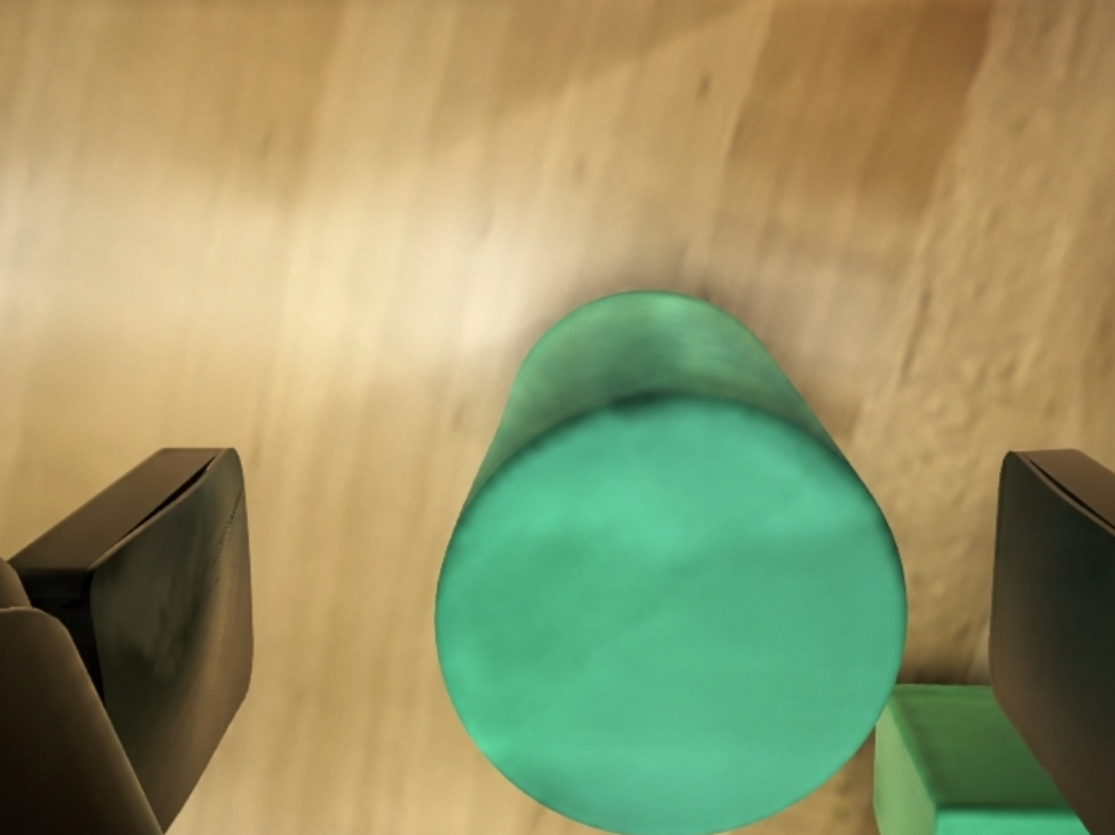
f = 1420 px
gripper aperture needed for the green cylinder block at [669, 532]? Answer in centimetres. Answer: 3.7
Range to the green cylinder block at [669, 532]? Answer in centimetres. Answer: 11.2
